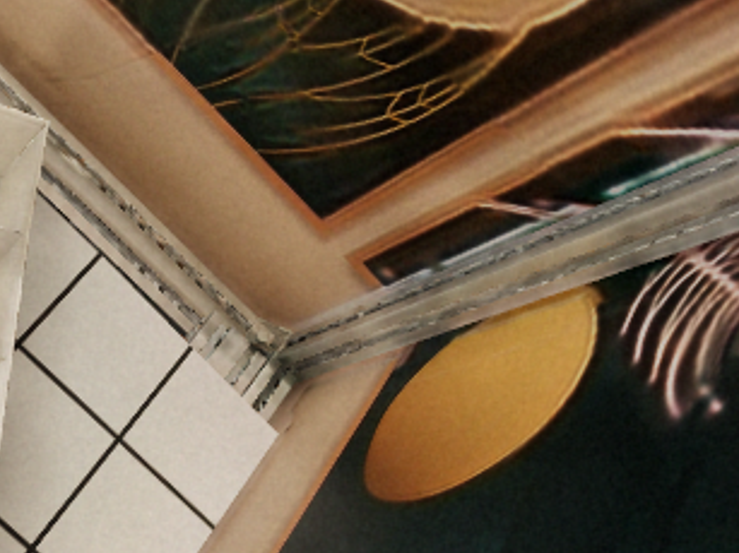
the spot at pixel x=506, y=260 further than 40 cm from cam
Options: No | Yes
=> Yes
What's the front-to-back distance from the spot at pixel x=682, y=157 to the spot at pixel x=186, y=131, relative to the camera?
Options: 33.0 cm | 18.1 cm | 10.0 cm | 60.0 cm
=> 18.1 cm
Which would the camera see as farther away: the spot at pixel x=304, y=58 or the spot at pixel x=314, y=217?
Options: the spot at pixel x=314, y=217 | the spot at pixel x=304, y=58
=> the spot at pixel x=314, y=217
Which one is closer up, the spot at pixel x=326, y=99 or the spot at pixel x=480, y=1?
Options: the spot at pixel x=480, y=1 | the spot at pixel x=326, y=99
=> the spot at pixel x=480, y=1
